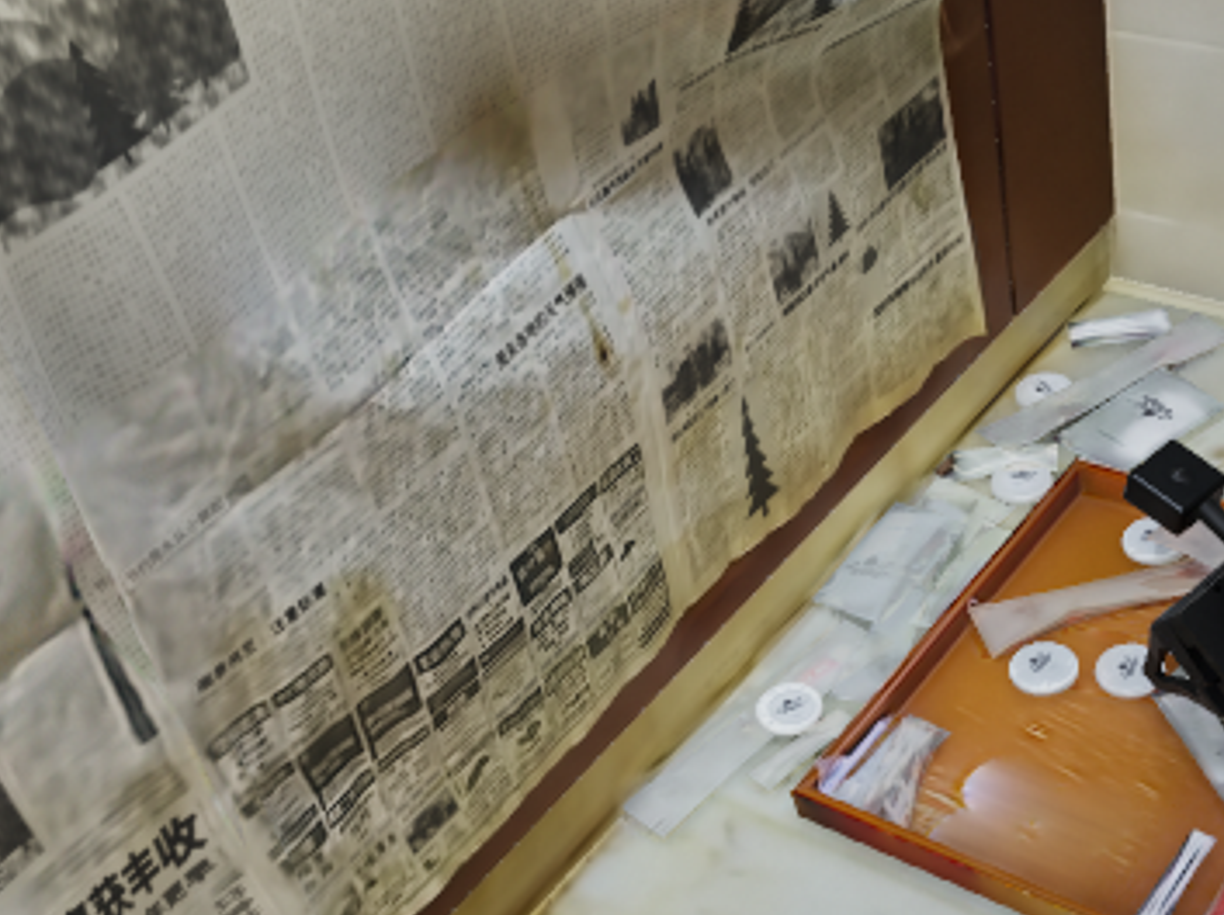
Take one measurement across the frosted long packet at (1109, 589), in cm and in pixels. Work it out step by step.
True size ≈ 15.3 cm
Edge pixels: (978, 634), (1195, 561)
Size in the image = √((1195 - 978)² + (634 - 561)²) = 229 px
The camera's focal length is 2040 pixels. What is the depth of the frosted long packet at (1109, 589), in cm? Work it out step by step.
Distance = focal length × true size / size in the image = 2040 × 15.3 / 229 = 136.3 cm
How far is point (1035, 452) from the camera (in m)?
1.464
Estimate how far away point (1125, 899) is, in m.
1.155
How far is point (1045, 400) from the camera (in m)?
1.496
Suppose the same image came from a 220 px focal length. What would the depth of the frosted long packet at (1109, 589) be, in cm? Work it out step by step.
Distance = focal length × true size / size in the image = 220 × 15.3 / 229 = 14.7 cm
